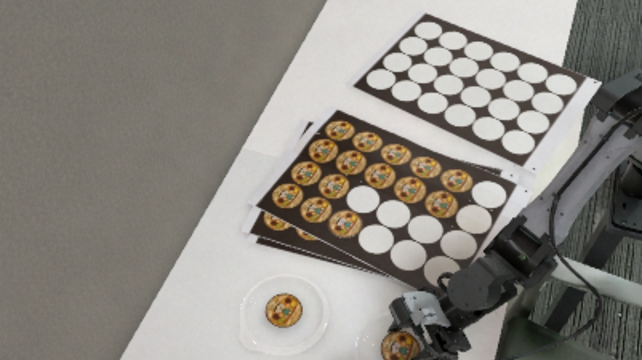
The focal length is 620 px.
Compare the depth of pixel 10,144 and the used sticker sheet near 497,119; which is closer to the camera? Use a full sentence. Looking at pixel 10,144 and the used sticker sheet near 497,119, what sits nearer the lens is pixel 10,144.
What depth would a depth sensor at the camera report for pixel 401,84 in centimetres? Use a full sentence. The distance between the lens and pixel 401,84 is 138 centimetres.
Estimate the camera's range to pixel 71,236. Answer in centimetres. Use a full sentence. From where the picture was taken, pixel 71,236 is about 79 centimetres away.
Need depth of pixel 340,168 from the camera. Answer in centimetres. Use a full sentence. Pixel 340,168 is at a depth of 123 centimetres.
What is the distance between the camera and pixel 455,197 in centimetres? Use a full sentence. The camera sees pixel 455,197 at a depth of 118 centimetres.
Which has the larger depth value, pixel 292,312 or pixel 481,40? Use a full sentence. In terms of distance to the camera, between pixel 292,312 and pixel 481,40 the larger belongs to pixel 481,40.
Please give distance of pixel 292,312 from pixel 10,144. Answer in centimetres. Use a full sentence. The distance separating pixel 292,312 and pixel 10,144 is roughly 54 centimetres.
